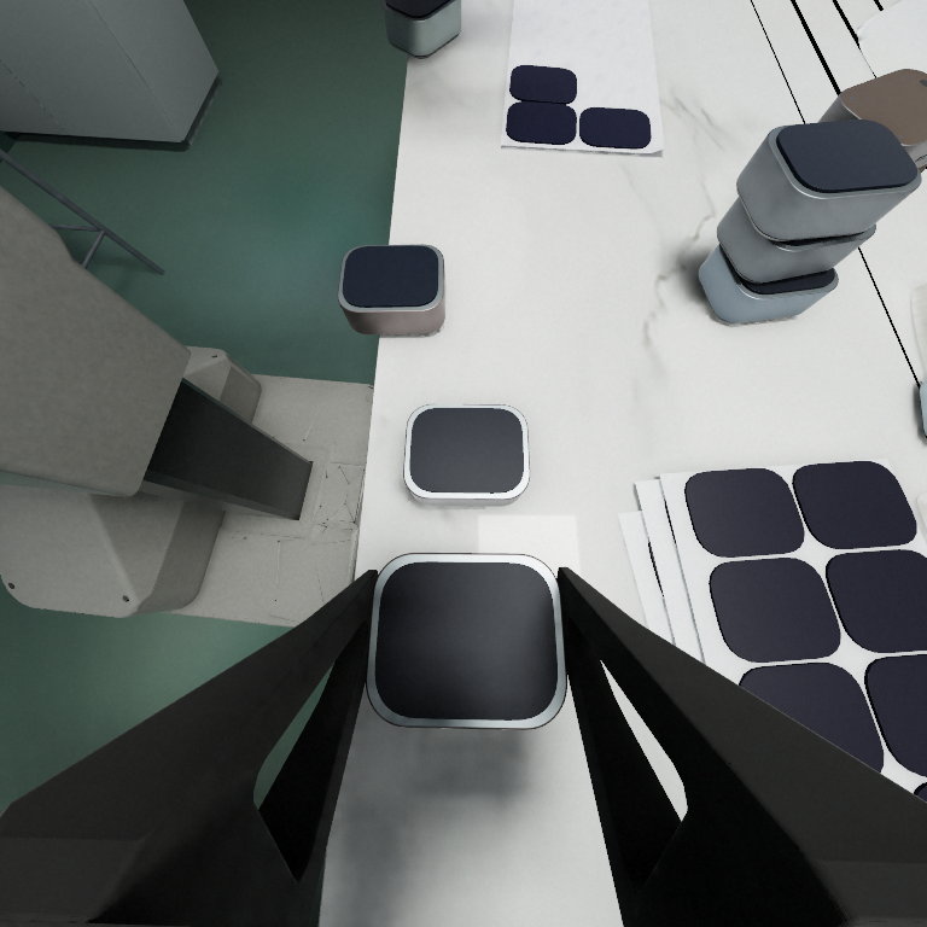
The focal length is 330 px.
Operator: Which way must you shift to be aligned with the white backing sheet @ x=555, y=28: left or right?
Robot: Right.
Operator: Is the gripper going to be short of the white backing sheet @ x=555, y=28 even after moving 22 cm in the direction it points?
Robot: Yes.
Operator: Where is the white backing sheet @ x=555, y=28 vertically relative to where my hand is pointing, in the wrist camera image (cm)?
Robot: 29.7 cm up.
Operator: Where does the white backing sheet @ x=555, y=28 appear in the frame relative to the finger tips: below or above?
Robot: Above.
